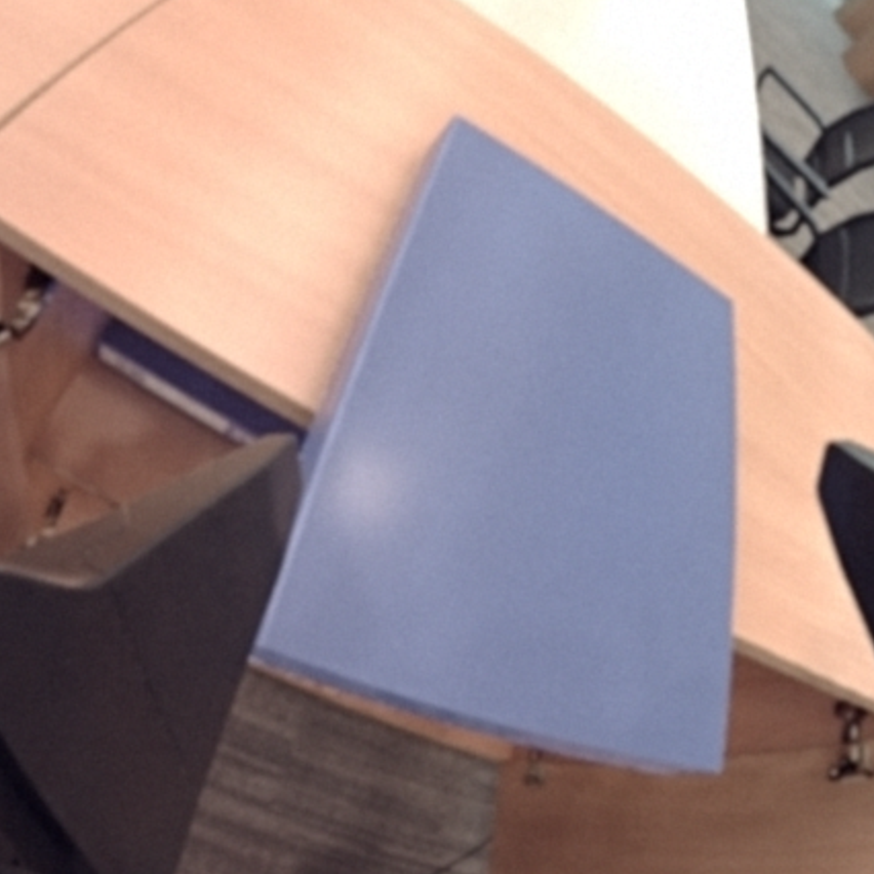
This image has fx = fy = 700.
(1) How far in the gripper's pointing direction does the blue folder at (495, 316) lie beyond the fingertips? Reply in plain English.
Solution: Approx. 235 millimeters.
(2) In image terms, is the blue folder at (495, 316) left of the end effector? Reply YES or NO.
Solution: YES
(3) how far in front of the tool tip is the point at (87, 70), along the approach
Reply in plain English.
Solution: The point at (87, 70) is 256 millimeters ahead.
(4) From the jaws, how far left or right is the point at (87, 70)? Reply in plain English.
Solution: My estimate is 242 millimeters left.
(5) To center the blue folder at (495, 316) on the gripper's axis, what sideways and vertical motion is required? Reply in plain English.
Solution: It's 17 millimeters left and 48 millimeters down.
